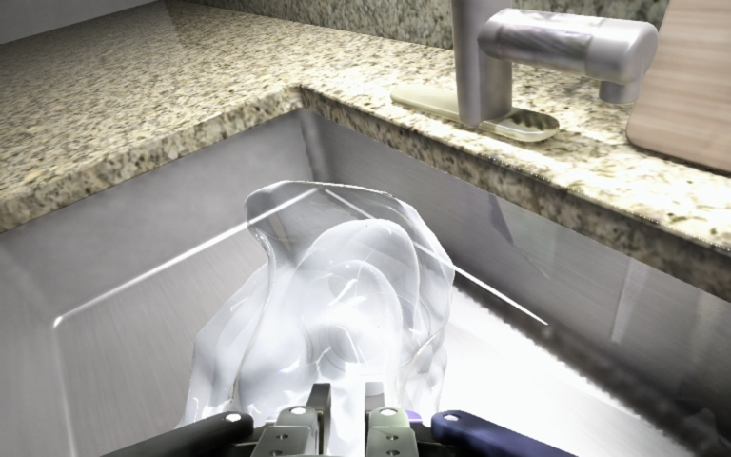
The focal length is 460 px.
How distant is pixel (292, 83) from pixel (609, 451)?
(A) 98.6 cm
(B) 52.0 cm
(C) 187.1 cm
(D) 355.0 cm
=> B
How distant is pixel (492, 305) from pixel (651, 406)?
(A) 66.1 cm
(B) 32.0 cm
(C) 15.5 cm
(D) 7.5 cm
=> C
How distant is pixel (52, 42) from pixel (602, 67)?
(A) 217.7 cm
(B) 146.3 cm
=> B
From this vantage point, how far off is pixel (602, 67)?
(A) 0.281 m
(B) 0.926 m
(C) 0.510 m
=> A
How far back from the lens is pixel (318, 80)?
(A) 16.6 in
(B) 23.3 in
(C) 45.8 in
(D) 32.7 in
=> B
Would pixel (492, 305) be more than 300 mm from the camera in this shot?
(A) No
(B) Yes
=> B
